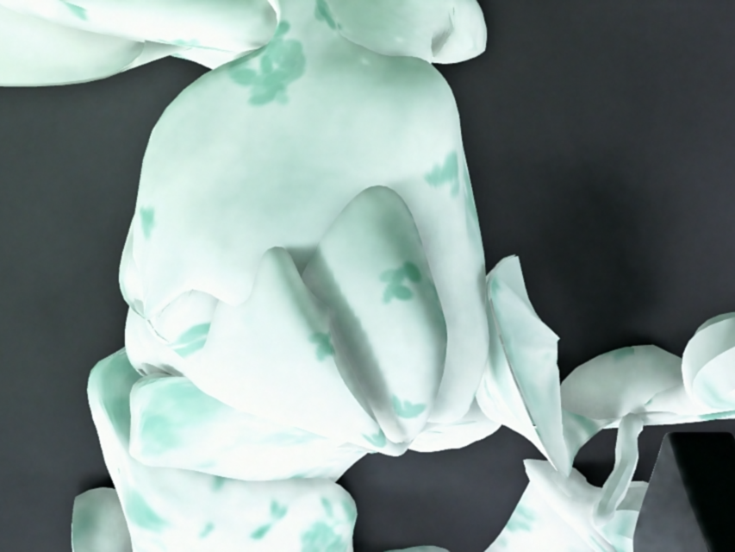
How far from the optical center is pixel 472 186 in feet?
0.57

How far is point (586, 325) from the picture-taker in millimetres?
182

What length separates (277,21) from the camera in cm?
14.3

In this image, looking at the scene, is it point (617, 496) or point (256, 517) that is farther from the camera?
point (256, 517)

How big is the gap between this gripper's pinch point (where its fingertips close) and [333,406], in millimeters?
17

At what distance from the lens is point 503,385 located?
0.15m

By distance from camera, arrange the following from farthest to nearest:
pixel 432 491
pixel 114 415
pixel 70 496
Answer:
pixel 70 496 → pixel 432 491 → pixel 114 415

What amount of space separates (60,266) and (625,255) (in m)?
0.12

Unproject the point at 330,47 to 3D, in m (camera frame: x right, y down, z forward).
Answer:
(-0.006, -0.037, 0.143)

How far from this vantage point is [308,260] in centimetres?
14.0

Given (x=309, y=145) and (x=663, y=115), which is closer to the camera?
(x=309, y=145)

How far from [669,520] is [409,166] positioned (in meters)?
0.07

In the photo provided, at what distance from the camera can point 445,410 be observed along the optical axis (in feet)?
0.49

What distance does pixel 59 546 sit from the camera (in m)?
0.24

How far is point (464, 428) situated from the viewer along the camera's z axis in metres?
0.18

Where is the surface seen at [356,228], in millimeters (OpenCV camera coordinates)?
(-2, -7, 134)

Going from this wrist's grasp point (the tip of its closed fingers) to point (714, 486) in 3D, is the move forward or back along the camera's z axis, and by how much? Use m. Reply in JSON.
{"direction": "back", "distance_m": 0.024}

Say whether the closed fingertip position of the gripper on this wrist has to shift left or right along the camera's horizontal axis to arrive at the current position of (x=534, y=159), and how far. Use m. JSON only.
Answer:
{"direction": "right", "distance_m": 0.042}

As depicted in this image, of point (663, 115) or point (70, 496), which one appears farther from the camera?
point (70, 496)

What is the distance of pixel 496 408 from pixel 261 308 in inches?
2.17

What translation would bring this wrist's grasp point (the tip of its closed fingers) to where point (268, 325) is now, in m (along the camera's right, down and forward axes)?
(-0.005, -0.010, 0.021)

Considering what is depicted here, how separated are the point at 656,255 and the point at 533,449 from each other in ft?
0.17

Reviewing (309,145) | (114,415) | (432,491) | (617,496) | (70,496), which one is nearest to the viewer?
(309,145)

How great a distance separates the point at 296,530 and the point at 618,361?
8.0cm

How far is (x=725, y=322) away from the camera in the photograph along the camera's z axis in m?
0.15

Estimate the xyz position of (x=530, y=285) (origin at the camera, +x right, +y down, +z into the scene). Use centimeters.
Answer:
(3.3, 0.2, 18.0)

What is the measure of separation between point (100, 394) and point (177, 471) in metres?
0.02
